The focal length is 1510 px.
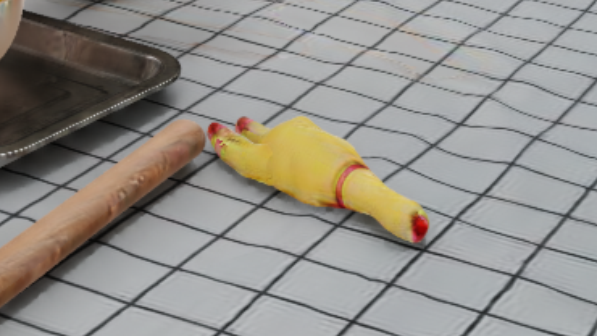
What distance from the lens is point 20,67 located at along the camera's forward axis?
0.920 metres

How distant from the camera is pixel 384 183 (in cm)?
79.3

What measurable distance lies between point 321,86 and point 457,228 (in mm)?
188

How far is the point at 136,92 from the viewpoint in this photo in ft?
2.786

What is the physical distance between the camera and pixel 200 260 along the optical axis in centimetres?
72.3

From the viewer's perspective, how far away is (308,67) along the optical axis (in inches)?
37.18

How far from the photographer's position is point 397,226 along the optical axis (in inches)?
28.99

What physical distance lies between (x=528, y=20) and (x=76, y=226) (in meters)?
0.438

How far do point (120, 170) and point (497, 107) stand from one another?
0.836 feet

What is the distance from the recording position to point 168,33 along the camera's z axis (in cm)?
98.6

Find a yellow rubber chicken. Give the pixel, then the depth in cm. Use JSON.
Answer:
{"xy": [300, 162], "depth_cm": 77.2}

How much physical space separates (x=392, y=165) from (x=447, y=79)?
5.39 inches

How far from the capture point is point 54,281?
0.701 metres

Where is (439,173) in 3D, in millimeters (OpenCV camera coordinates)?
(77, 3, 818)

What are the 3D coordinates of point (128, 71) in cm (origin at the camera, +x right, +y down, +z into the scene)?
(-10.1, -5.7, 90.6)
